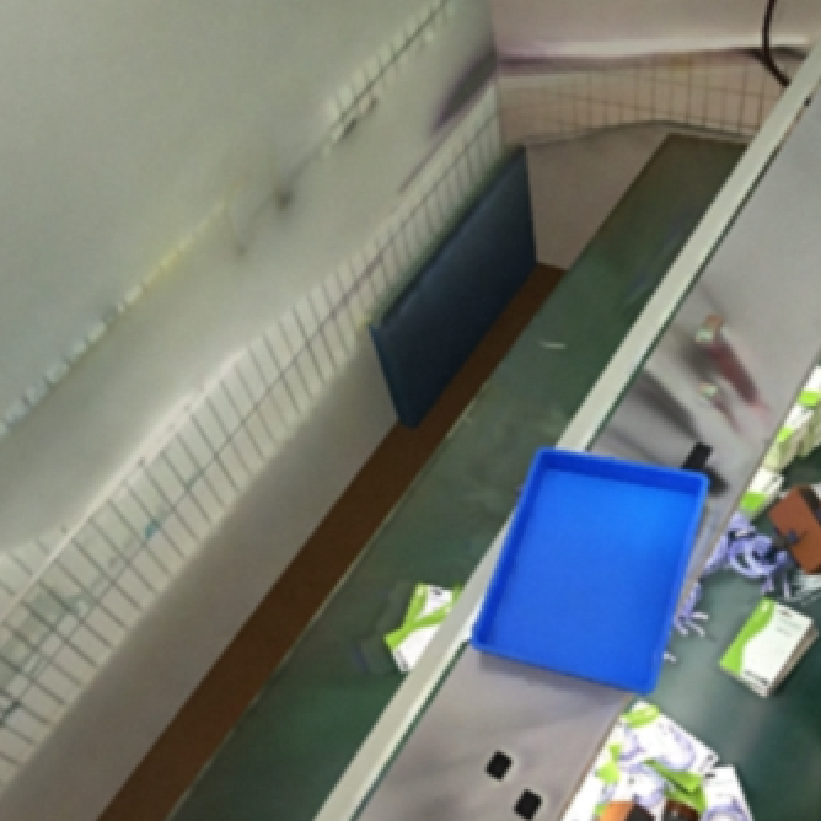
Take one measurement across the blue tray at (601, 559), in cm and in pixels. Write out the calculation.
Real span ≈ 30.1 cm
Edge pixels: (504, 540), (681, 587)
Span in pixels = √((681 - 504)² + (587 - 540)²) = 183 px
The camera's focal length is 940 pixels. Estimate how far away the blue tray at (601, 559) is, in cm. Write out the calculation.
Depth = focal length · real span / span in pixels = 940 · 30.1 / 183 = 154.6 cm
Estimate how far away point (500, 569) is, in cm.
164.0
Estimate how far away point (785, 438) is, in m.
1.974
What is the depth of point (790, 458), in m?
2.094
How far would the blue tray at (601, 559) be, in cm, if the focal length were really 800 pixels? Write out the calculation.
Depth = focal length · real span / span in pixels = 800 · 30.1 / 183 = 131.6 cm
